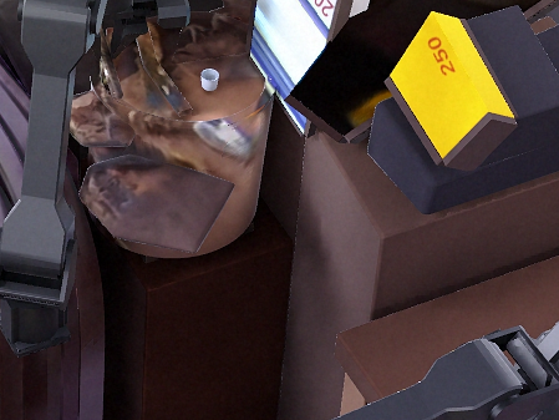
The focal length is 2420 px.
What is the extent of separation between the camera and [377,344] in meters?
2.784

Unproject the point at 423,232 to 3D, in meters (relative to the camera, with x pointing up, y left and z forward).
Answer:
(-0.026, -0.166, 2.782)

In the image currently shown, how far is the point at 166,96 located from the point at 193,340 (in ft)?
1.191

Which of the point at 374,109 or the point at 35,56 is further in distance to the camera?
the point at 374,109

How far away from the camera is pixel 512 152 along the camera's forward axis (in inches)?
109.28

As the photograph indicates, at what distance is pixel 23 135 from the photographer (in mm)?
2852

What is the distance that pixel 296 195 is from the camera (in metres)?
3.008

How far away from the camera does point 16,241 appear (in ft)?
8.380

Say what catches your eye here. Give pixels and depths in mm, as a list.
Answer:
- brown angular slab (131,212): 2816 mm
- yellow box (448,110): 2731 mm

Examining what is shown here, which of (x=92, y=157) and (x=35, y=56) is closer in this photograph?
(x=35, y=56)

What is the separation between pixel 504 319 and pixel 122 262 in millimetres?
514

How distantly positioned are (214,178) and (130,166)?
10.2cm

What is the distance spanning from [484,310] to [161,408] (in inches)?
21.02

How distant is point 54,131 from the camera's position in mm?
2518

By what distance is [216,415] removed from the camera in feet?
10.602

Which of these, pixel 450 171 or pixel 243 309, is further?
pixel 243 309

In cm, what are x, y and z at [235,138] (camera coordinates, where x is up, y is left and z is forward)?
(8.5, 5.2, 288.5)

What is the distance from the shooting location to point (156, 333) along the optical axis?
3052 mm
